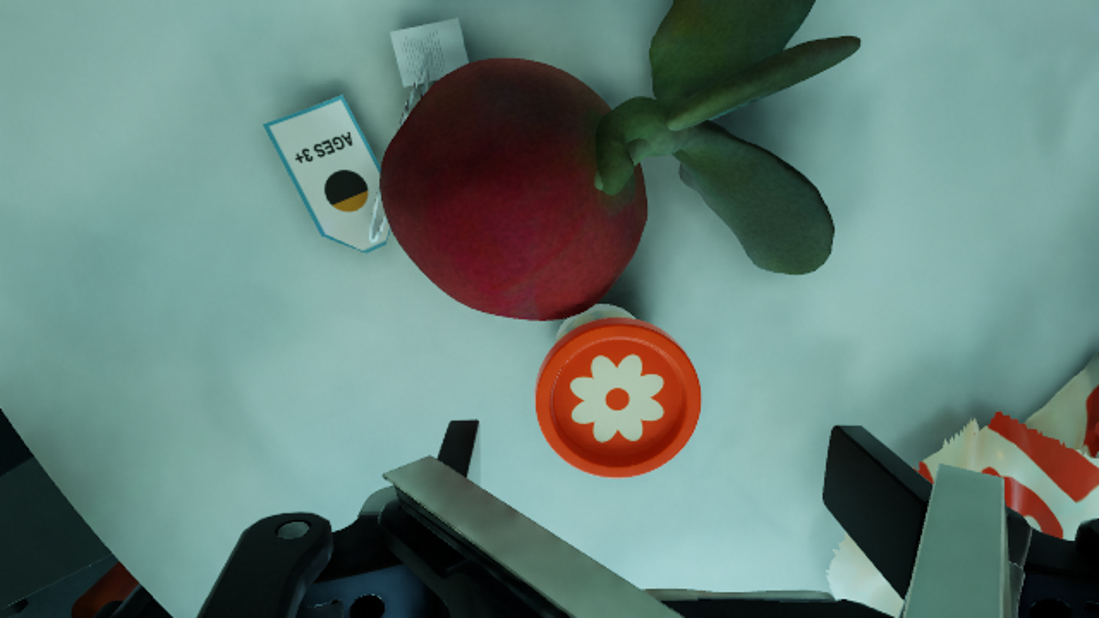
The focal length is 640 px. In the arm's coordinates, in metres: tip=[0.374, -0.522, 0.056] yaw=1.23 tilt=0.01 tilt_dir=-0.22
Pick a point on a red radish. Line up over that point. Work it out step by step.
Red radish: pixel (476, 201)
Where the gripper would land: (628, 390)
Error right in the picture ≈ -0.045 m
Error up in the picture ≈ 0.059 m
Picture right, in the arm's axes = (cos(yaw), sin(yaw)) = (cos(1.23), sin(1.23)) = (0.334, 0.942)
Picture up, in the arm's axes = (-sin(yaw), cos(yaw)) = (-0.942, 0.334)
Move = error right × picture right + error up × picture up = -0.045 × (0.334, 0.942) + 0.059 × (-0.942, 0.334) = (-0.071, -0.023) m
Goal = tip + move = (0.374, -0.522) + (-0.071, -0.023) = (0.303, -0.545) m
Distance to move = √((-0.071)² + (-0.023)²) = 0.075 m
Already lined up (within 0.02 m)? 0.075 ≥ 0.02, so no
